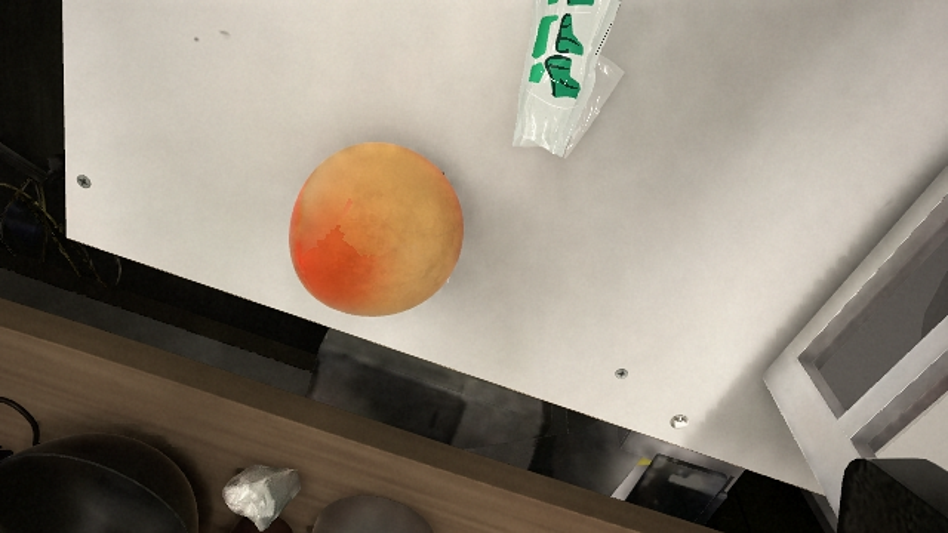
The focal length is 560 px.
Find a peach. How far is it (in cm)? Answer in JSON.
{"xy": [347, 243], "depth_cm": 20.1}
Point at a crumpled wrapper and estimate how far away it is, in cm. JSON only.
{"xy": [271, 486], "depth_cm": 47.5}
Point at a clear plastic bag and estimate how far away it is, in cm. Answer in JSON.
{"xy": [562, 68], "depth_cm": 21.3}
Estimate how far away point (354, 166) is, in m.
0.21
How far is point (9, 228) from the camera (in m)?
1.30
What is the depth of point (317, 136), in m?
0.26
